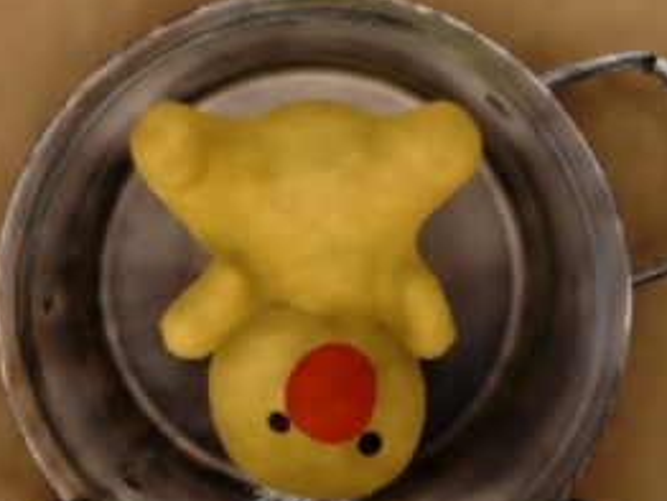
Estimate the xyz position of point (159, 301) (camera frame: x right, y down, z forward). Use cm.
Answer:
(-3.1, 0.9, 20.1)

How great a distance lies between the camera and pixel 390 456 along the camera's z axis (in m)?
0.18

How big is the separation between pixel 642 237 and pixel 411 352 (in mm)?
52

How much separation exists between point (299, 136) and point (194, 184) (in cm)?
1.8

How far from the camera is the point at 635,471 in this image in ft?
0.68

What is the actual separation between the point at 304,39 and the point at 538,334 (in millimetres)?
67

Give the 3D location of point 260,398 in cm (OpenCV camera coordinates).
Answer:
(-1.1, 2.3, 17.3)

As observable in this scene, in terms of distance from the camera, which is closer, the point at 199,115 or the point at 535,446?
the point at 199,115

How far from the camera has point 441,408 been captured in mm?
205

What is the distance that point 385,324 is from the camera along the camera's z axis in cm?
17.8

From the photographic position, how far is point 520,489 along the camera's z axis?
7.11 inches

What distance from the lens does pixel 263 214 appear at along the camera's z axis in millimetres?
171

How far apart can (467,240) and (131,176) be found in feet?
0.20

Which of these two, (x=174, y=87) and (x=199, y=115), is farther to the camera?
(x=174, y=87)

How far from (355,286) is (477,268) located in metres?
0.04

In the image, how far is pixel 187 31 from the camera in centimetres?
17.0

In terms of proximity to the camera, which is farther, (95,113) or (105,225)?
(105,225)

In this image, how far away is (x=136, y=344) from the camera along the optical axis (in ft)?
0.66

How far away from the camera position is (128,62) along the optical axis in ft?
0.56

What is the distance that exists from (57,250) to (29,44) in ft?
0.13

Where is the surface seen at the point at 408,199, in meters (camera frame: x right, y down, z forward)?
(0.011, -0.008, 0.167)
